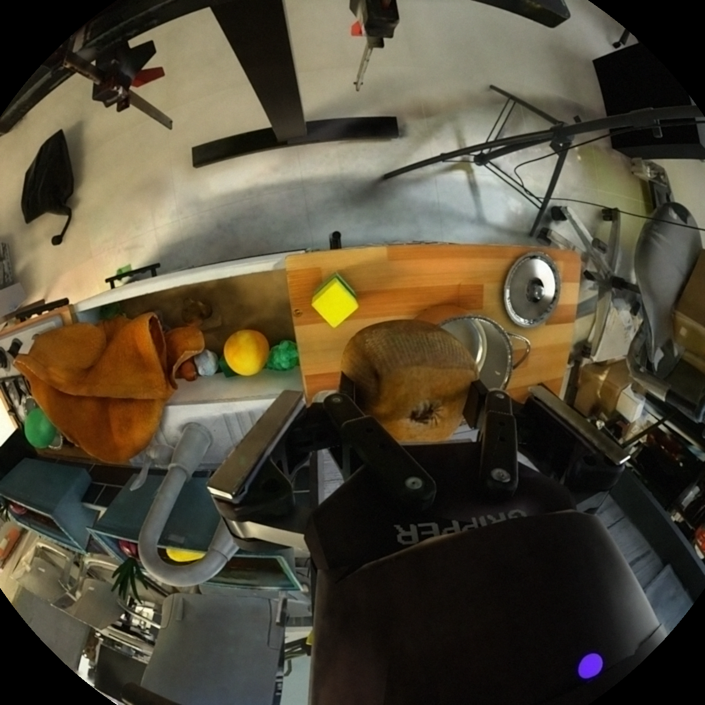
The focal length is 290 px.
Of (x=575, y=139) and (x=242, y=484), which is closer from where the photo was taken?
(x=242, y=484)

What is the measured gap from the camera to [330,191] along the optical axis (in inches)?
29.76

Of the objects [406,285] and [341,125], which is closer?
[406,285]

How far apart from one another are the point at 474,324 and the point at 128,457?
19.91 inches

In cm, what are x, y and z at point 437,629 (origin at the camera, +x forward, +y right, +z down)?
(2.5, 1.1, 3.6)

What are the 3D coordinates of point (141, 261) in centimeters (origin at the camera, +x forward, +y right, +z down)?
(75.6, -69.3, -29.8)

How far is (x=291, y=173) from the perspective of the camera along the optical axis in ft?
2.366

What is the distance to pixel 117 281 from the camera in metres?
0.764

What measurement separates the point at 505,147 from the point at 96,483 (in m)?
1.119

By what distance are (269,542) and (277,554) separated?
191 mm

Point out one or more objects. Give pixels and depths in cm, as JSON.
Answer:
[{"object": "orange cloth", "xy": [109, 403], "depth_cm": 31.8}, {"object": "tripod stand", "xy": [564, 130], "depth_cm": 35.3}, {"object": "yellow block", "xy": [334, 292], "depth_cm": 24.3}, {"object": "steel lid", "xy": [536, 305], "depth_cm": 32.6}, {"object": "chair", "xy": [681, 386], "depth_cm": 47.0}, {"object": "grey faucet spout", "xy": [196, 573], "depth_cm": 16.8}]

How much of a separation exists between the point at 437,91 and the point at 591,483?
106.2 centimetres

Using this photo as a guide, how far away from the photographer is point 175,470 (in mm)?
277

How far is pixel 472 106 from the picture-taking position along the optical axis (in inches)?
26.08

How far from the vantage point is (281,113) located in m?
0.487

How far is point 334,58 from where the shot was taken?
1.878ft

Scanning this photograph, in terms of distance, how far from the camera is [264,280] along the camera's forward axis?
0.373m

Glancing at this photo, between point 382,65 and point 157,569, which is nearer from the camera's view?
point 157,569
